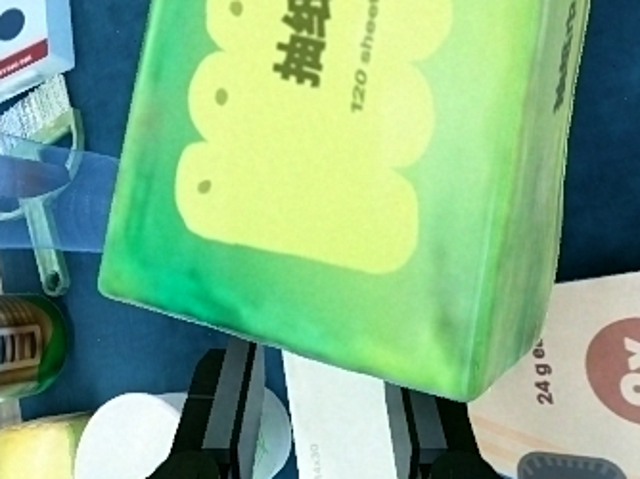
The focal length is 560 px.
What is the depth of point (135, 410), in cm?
26.4
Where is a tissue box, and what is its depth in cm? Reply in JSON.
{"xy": [301, 104], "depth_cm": 11.5}
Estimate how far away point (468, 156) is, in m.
0.100
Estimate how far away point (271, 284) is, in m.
0.114
